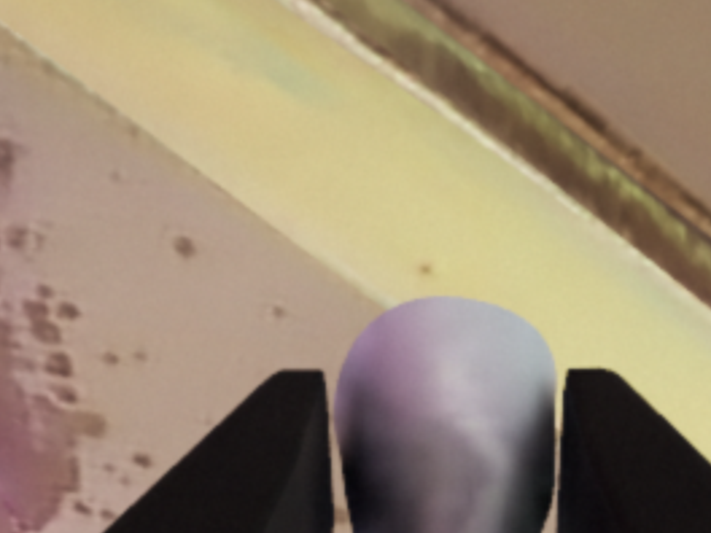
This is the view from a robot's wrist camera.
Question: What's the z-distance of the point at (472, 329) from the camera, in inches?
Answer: 3.5 in

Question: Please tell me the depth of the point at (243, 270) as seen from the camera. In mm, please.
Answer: 182 mm

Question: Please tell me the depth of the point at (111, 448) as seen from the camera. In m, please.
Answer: 0.197 m

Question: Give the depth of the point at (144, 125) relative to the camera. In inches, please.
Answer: 6.8 in

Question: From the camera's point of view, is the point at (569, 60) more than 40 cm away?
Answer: no

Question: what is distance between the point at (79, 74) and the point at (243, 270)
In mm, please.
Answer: 29 mm

